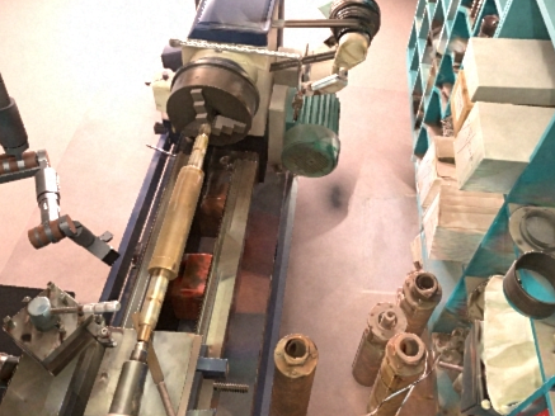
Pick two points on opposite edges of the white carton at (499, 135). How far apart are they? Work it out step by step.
True size: about 24.4 cm
Edge pixels: (471, 191), (515, 105)
Size in the image = sqrt((515 - 471)^2 + (191 - 105)^2) = 97 px
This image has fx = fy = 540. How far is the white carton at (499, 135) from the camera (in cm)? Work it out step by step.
Depth = focal length * true size / size in the image = 540 * 24.4 / 97 = 135.8 cm
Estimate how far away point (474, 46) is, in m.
1.477
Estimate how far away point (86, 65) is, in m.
3.277
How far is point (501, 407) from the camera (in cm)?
127.0
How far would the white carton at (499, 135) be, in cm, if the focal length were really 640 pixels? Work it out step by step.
Depth = focal length * true size / size in the image = 640 * 24.4 / 97 = 161.0 cm
